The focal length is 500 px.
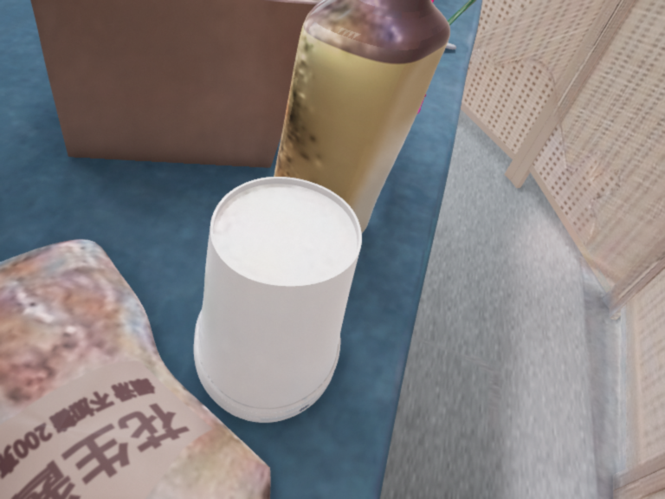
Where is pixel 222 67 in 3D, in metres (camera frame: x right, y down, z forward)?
(-0.063, -0.104, 0.286)

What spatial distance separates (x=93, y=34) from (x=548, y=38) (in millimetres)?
1366

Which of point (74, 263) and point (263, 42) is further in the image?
point (263, 42)

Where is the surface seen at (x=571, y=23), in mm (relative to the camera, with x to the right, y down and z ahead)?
(609, -573, 1274)

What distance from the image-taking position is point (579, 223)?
4.484ft

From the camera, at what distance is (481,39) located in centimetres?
154.1

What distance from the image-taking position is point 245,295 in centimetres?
17.5

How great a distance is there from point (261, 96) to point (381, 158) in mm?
103

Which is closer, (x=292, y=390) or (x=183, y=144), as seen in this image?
(x=292, y=390)

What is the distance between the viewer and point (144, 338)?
241 millimetres

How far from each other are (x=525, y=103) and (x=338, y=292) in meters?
1.47

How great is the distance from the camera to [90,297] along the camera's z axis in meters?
0.24

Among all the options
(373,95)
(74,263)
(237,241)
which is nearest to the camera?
(237,241)

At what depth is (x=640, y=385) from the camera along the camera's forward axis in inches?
41.54

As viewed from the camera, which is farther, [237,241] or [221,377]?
[221,377]

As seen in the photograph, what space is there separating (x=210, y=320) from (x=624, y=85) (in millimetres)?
1288

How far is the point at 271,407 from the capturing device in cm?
22.8

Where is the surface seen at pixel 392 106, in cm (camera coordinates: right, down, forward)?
(2.6, -6.0, 21.3)

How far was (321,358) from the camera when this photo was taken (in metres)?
0.22

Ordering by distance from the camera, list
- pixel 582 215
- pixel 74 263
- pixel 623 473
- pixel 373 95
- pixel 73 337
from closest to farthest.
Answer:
1. pixel 373 95
2. pixel 73 337
3. pixel 74 263
4. pixel 623 473
5. pixel 582 215

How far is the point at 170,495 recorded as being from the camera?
0.20 metres

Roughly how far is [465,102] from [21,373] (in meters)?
1.67

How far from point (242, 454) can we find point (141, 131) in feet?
0.69
